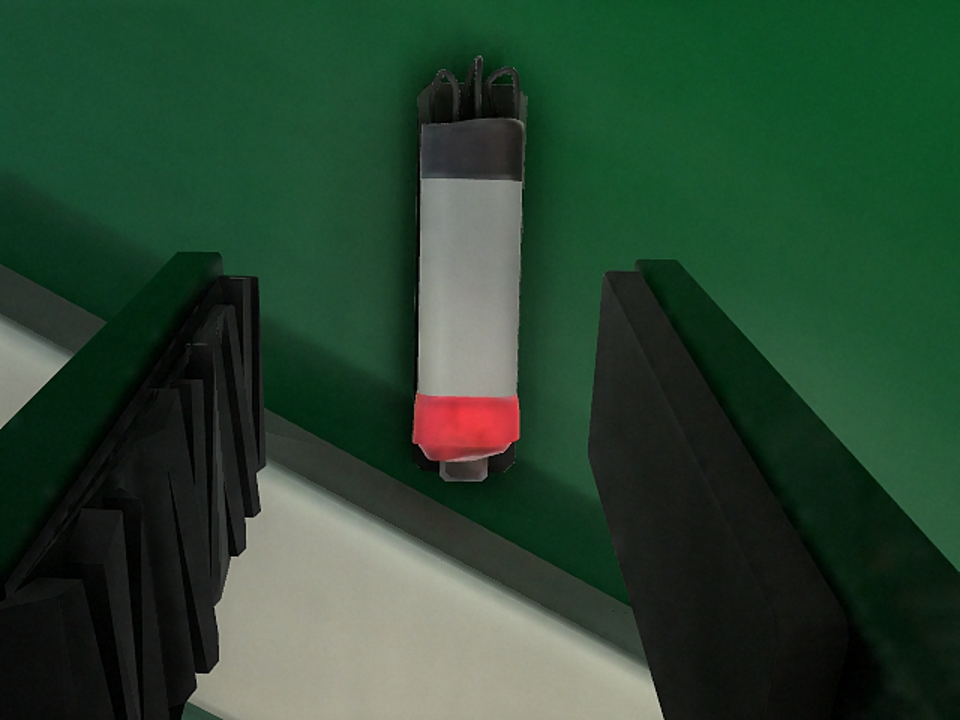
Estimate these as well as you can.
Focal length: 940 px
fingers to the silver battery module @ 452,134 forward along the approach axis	7.5 cm
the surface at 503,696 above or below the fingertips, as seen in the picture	below
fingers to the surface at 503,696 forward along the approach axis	4.0 cm
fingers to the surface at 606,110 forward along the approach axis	9.1 cm
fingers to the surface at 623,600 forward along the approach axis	6.6 cm
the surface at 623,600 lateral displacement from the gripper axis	3.5 cm to the right
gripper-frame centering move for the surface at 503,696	1.0 cm to the right / 7.9 cm down
